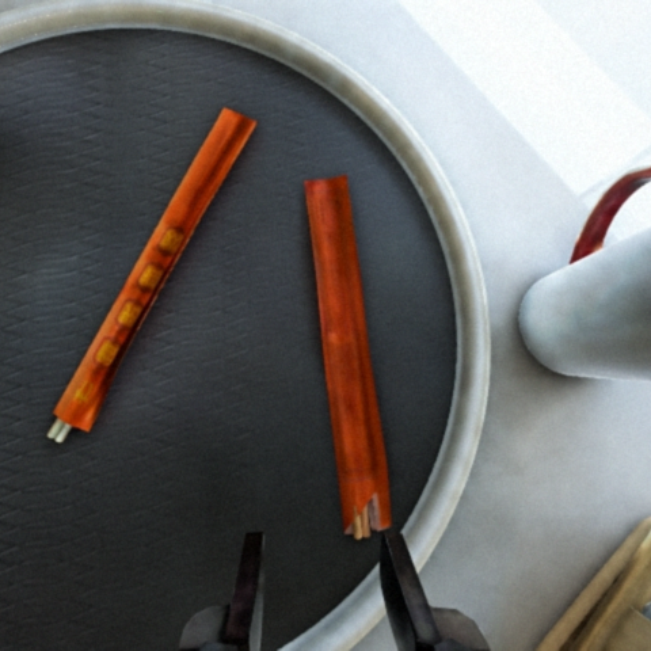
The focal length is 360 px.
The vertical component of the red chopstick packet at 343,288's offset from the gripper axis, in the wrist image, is eight centimetres up.
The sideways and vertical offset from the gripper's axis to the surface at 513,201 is fifteen centimetres to the right and fourteen centimetres up.
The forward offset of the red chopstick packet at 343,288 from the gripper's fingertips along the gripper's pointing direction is twelve centimetres.
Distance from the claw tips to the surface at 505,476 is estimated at seventeen centimetres.
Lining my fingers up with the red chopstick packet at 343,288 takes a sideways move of two centimetres to the right.
